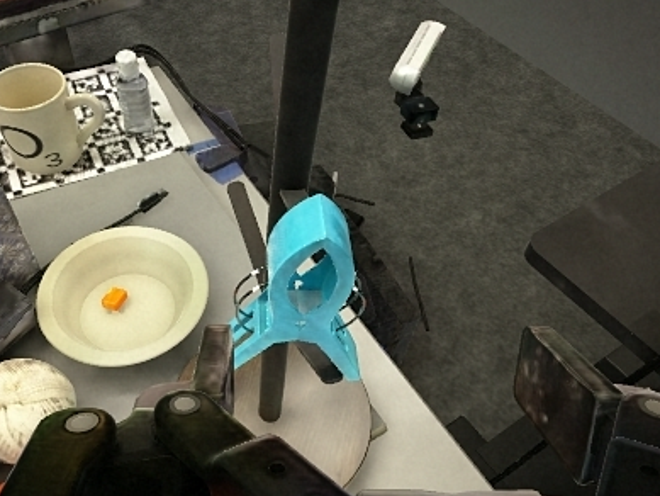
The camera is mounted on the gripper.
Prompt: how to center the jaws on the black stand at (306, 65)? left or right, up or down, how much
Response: Shift it 1.1 centimeters left and 7.3 centimeters up.

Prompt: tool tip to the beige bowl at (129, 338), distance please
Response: I estimate 42.7 centimeters.

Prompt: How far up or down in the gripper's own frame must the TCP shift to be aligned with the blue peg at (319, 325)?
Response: Move 3.5 centimeters down.

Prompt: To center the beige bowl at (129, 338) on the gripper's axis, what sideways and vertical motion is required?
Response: Shift 14.8 centimeters left and 17.3 centimeters down.

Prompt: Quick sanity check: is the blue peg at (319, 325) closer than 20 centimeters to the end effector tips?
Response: Yes.

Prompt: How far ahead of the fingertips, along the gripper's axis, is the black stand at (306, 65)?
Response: I'd say 10.2 centimeters.

